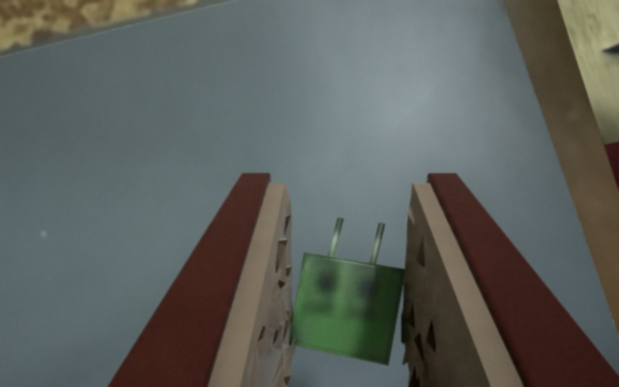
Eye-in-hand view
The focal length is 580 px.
So how far is the green terminal @ 334,302 from the spot at pixel 300,223 in m? No need to be exact. Digits only.
Answer:
0.06
Depth estimate for the green terminal @ 334,302, please. Answer in m. No need to be exact. Digits only.
Answer:
0.07
I want to know how far the spot at pixel 36,116 is from the camera. Answer in m. No need to be exact. Digits only.
Answer:
0.13
Distance of the spot at pixel 474,133 relative to the spot at pixel 213,104 in m? No need to be exact. Digits only.
Answer:
0.06
Estimate the distance that separates the spot at pixel 570,269 and the spot at pixel 36,116. Answer in m. No need to be exact. Digits only.
Answer:
0.12
Is distance camera to the spot at pixel 300,223 smaller than 0.08 m?
Answer:
Nope
how far away is the spot at pixel 474,133 from the camera in this shot
Answer in m. No need to be exact. Digits only.
Answer:
0.13
